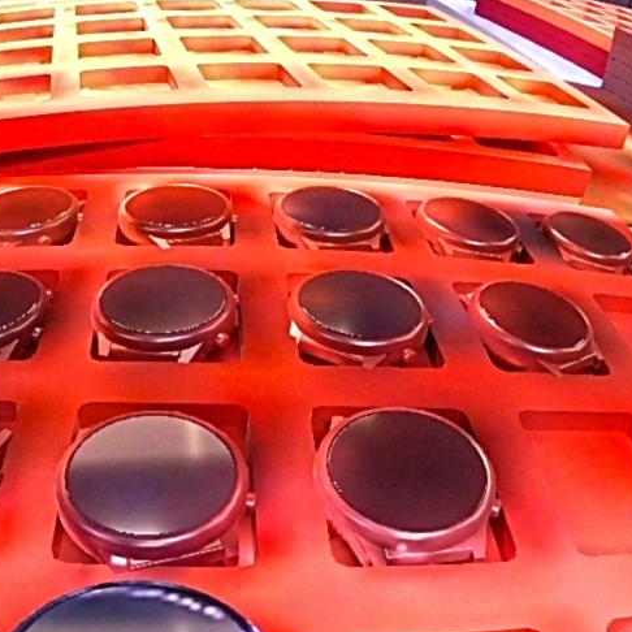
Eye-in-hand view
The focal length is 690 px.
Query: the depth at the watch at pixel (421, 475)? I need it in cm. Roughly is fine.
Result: 18 cm
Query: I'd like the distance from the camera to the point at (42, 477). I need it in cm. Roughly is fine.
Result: 16 cm
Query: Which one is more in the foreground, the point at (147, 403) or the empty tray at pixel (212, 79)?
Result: the point at (147, 403)
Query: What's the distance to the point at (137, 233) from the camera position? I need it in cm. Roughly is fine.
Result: 28 cm
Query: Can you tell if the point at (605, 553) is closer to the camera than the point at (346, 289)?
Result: yes
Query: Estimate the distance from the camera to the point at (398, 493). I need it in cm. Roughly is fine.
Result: 17 cm
